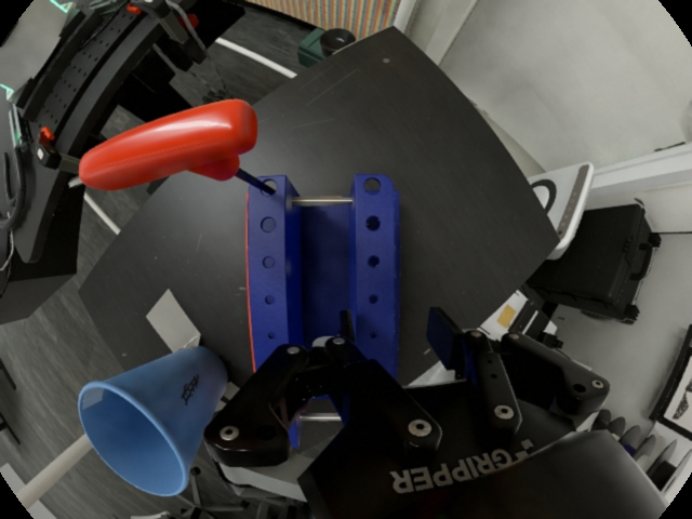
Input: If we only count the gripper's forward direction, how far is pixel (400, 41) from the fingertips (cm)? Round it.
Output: 13 centimeters.
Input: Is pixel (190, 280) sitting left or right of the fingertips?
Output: Left.
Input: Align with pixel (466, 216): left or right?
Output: Right.
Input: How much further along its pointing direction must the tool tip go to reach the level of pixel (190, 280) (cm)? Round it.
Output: 9 centimeters.
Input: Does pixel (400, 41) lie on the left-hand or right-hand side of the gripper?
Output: Right.
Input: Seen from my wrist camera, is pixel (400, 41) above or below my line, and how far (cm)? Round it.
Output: Up: 25 centimeters.
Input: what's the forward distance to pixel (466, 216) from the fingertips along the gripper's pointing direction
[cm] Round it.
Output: 10 centimeters.
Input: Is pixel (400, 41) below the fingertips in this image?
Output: No.
